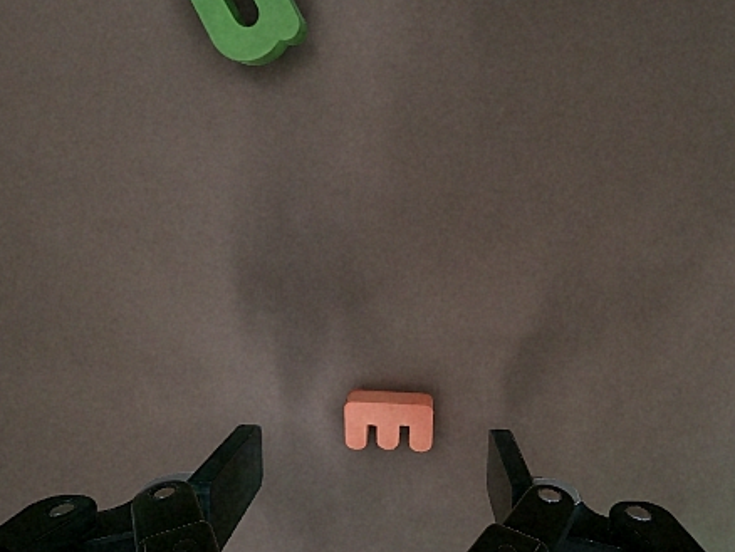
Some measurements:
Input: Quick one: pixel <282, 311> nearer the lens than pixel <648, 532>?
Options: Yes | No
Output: No
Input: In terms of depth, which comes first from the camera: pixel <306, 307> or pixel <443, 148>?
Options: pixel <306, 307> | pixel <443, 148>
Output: pixel <443, 148>
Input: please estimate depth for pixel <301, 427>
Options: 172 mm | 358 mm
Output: 172 mm
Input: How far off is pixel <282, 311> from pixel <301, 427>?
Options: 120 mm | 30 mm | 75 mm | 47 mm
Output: 47 mm
